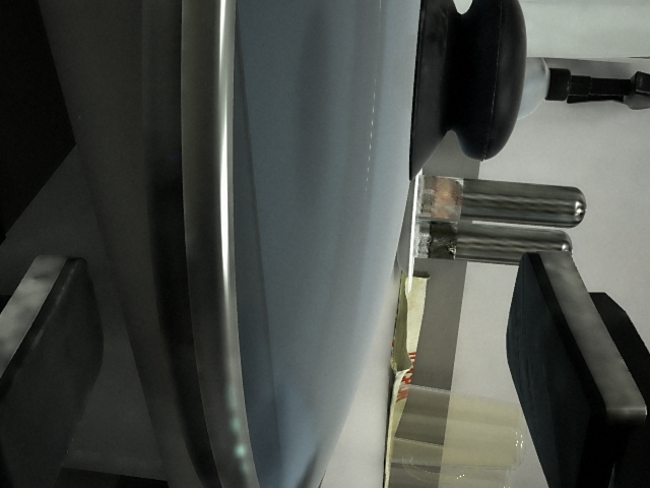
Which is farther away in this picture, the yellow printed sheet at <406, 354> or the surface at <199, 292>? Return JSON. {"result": "yellow printed sheet at <406, 354>"}
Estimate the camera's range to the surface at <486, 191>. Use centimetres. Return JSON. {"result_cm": 89.5}
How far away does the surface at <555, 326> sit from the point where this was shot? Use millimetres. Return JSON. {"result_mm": 96}
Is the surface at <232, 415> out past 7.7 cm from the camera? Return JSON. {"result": true}
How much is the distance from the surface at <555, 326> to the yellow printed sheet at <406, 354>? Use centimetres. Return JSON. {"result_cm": 95.0}
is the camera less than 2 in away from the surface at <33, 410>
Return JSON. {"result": false}
